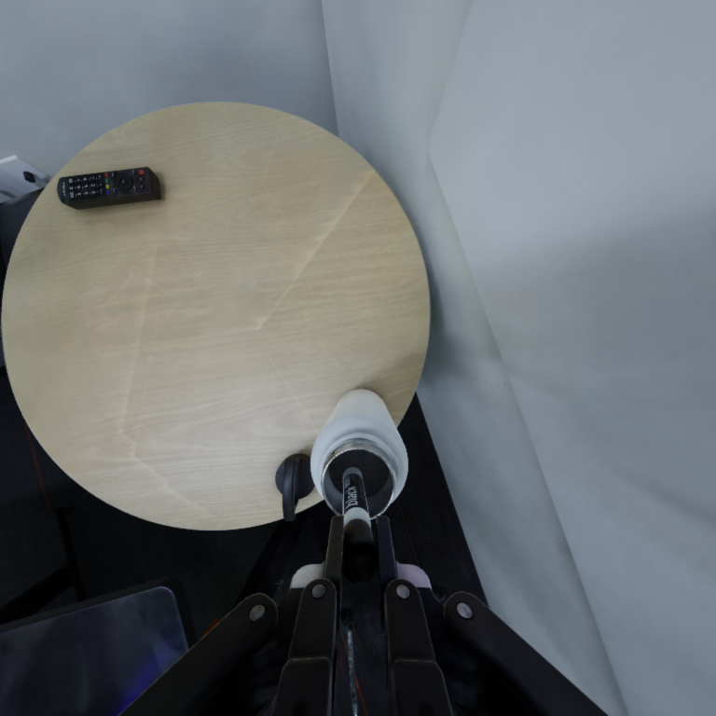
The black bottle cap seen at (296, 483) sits 38.4 cm from the camera.
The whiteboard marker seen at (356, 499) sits 15.5 cm from the camera.
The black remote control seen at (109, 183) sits 39.7 cm from the camera.
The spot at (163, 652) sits 31.5 cm from the camera.
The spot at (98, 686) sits 31.5 cm from the camera.
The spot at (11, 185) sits 70.6 cm from the camera.
